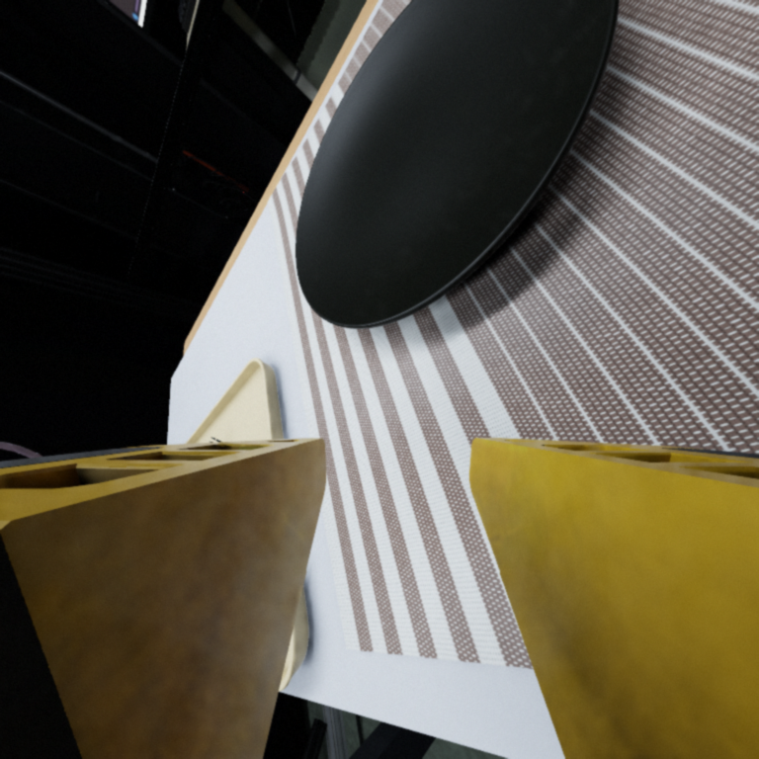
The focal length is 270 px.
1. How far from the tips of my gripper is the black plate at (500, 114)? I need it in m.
0.168 m
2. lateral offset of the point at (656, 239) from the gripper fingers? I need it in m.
right by 0.093 m
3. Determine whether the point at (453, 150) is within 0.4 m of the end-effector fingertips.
yes
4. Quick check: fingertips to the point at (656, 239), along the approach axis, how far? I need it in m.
0.038 m
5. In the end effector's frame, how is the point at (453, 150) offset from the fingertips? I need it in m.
right by 0.036 m, up by 0.125 m and forward by 0.109 m
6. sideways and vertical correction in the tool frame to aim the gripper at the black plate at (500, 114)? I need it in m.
right by 0.053 m and up by 0.131 m
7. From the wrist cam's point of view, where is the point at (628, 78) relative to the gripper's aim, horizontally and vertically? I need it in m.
right by 0.094 m and up by 0.129 m
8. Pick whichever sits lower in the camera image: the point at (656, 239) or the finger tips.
the finger tips
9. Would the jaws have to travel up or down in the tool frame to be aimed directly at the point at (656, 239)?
up
